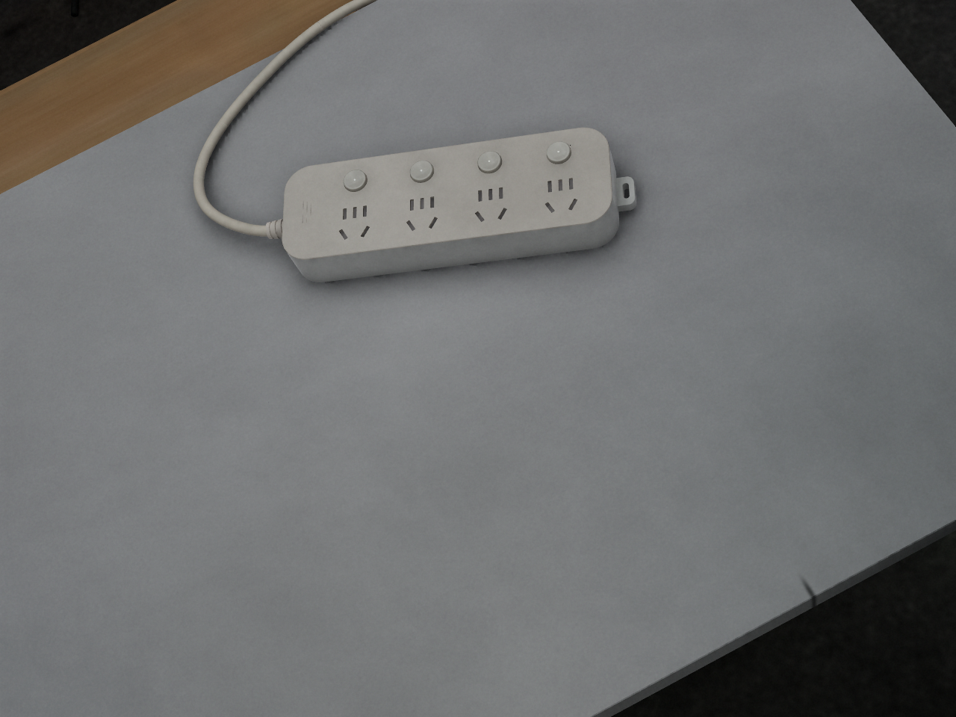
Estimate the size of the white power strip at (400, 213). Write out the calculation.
Physical size ≈ 22.8 cm
Endpoints: (266, 232), (634, 181)
Apparent size = √((634 − 266)² + (232 − 181)²) = 372 px
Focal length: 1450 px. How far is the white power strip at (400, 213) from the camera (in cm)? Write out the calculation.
Depth = focal length × physical size / apparent size = 1450 × 22.8 / 372 = 88.9 cm
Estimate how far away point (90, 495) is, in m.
0.871
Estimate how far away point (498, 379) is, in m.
0.845
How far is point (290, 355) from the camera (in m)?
0.884
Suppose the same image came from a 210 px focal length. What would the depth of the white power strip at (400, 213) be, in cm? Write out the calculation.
Depth = focal length × physical size / apparent size = 210 × 22.8 / 372 = 12.9 cm
